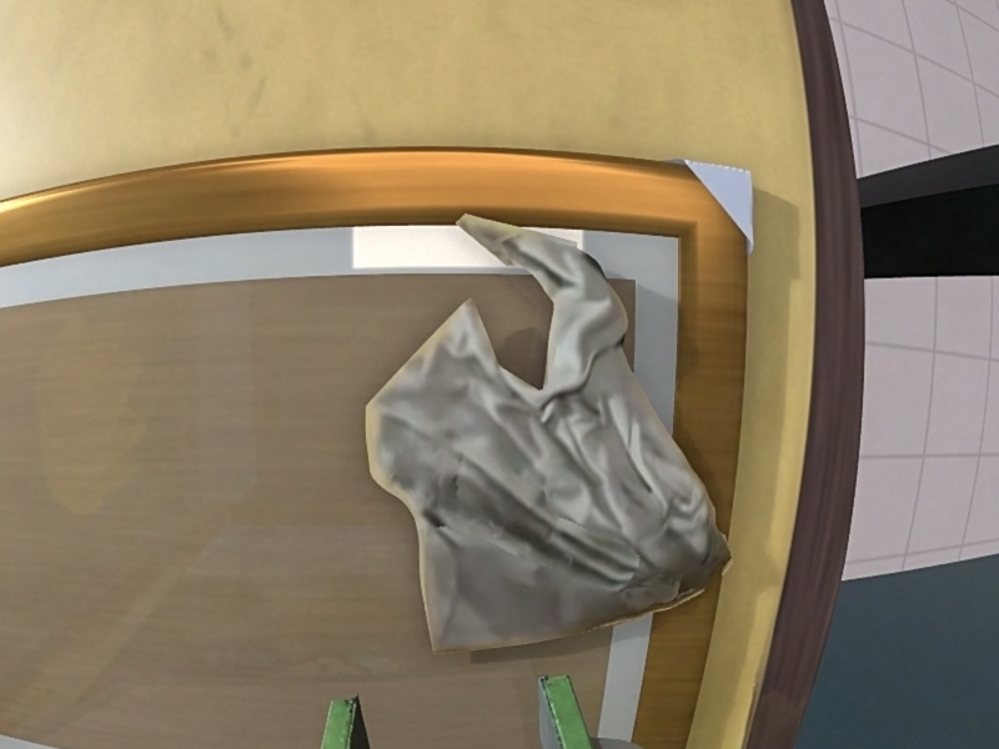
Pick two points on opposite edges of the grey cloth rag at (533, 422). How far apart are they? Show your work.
Physical span ≈ 11.1 cm
Opposite edges: (373, 479), (640, 385)
Span in the image = √((640 - 373)² + (479 - 385)²) = 283 px
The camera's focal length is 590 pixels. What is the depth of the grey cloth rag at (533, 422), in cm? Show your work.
Distance = focal length · physical span / span in the image = 590 · 11.1 / 283 = 23.1 cm
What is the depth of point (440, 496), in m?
0.22
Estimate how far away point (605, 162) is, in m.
0.21
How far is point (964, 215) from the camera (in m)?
0.45
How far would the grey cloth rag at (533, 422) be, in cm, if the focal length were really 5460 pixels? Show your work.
Distance = focal length · physical span / span in the image = 5460 · 11.1 / 283 = 214.2 cm
